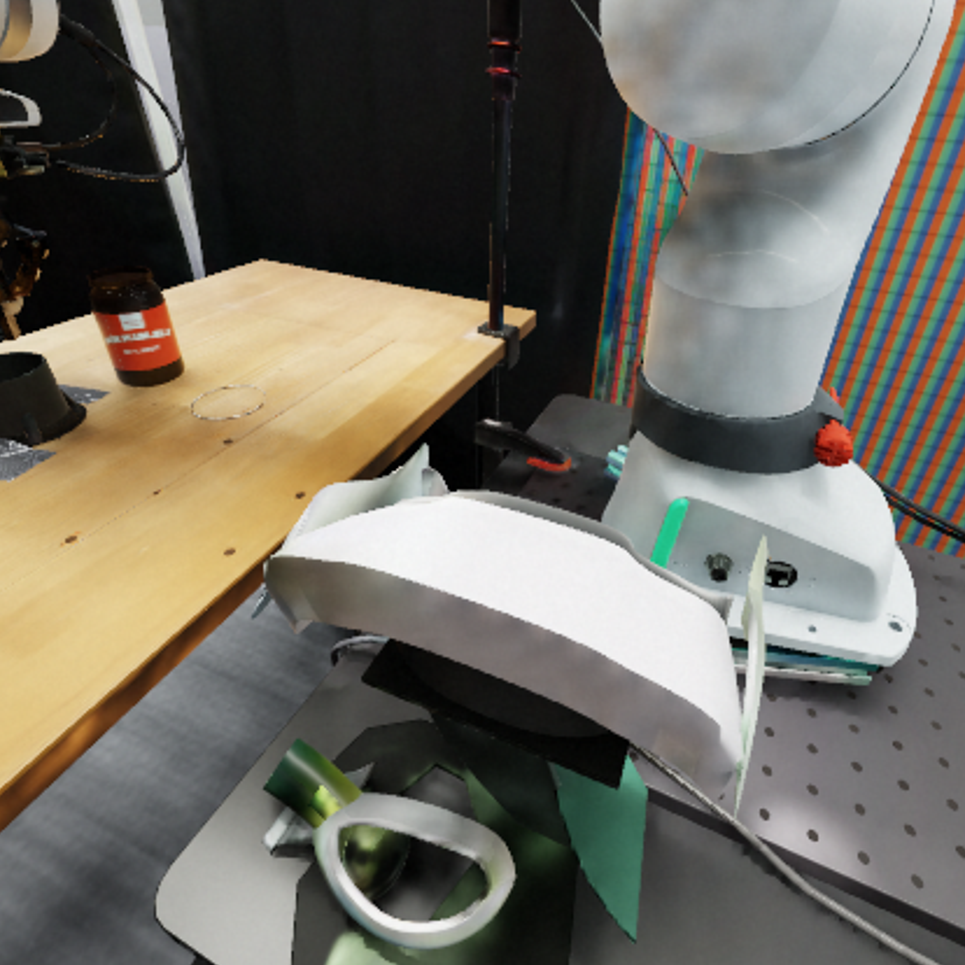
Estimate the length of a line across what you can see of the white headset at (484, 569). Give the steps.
True size: about 18.7 cm
Edges: (312, 499), (761, 682)
Size in the image = sqrt((761 - 312)^2 + (682 - 499)^2) = 485 px
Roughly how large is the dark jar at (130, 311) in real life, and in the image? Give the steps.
True size: about 14.2 cm
Edges: (116, 268), (156, 386)
Size in the image = sqrt((156 - 116)^2 + (386 - 268)^2) = 125 px
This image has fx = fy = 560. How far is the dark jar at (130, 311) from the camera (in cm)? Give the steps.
Distance from the camera = focal length * true size / size in the image = 560 * 14.2 / 125 = 63.6 cm
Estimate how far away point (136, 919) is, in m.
0.910
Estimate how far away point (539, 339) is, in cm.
117.1
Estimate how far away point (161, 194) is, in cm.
114.0
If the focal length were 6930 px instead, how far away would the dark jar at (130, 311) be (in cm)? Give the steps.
Distance from the camera = focal length * true size / size in the image = 6930 * 14.2 / 125 = 787.2 cm
